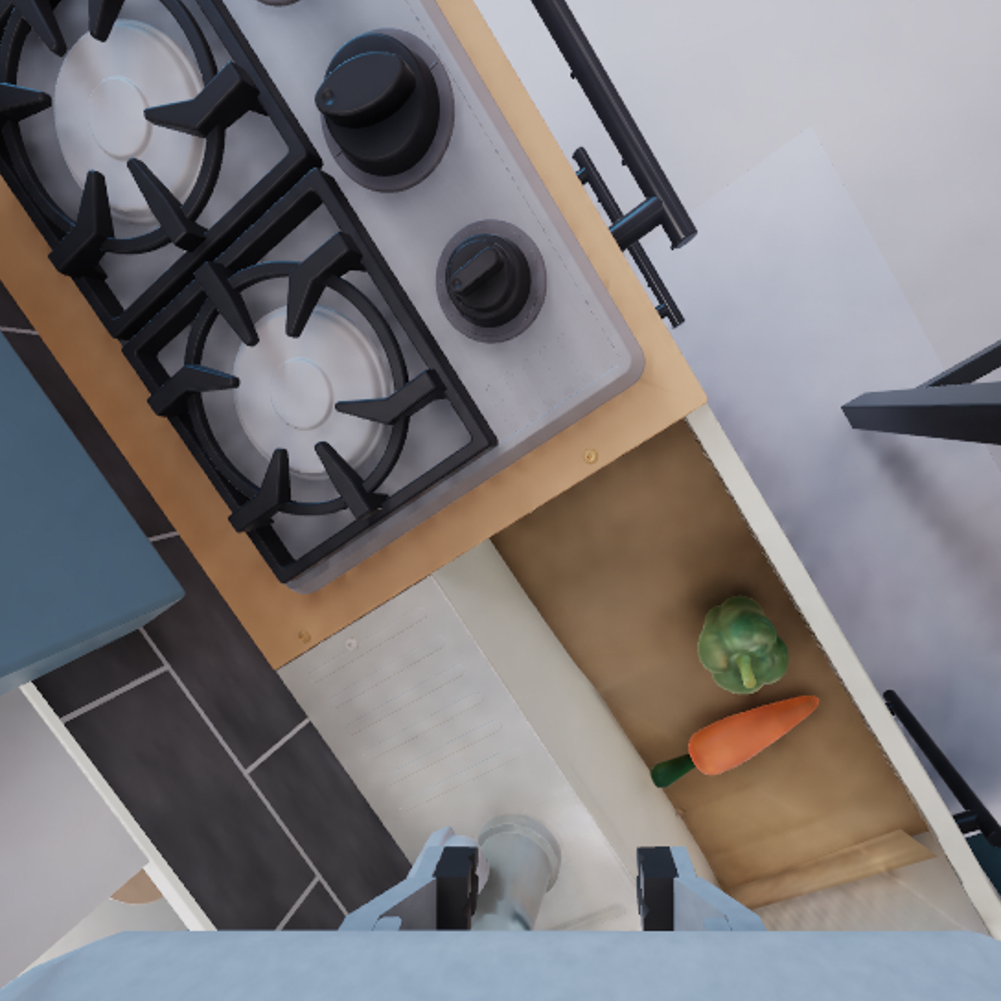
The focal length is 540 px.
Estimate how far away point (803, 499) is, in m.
0.745
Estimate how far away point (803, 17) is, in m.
0.634
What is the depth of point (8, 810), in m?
0.189
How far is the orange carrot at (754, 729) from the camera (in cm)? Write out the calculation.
Actual size: about 12.1 cm
Endpoints: (653, 780), (818, 698)
Apparent size = sqrt((818 - 653)^2 + (780 - 698)^2) = 184 px
Depth = focal length * actual size / apparent size = 540 * 12.1 / 184 = 35.5 cm
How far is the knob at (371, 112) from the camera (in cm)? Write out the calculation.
Actual size: about 4.7 cm
Endpoints: (338, 146), (424, 60)
Apparent size = sqrt((424 - 338)^2 + (146 - 60)^2) = 122 px
Depth = focal length * actual size / apparent size = 540 * 4.7 / 122 = 20.8 cm
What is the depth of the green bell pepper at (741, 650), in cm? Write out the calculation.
Actual size: about 5.4 cm
Endpoints: (714, 607), (763, 685)
Apparent size = sqrt((763 - 714)^2 + (685 - 607)^2) = 92 px
Depth = focal length * actual size / apparent size = 540 * 5.4 / 92 = 31.7 cm
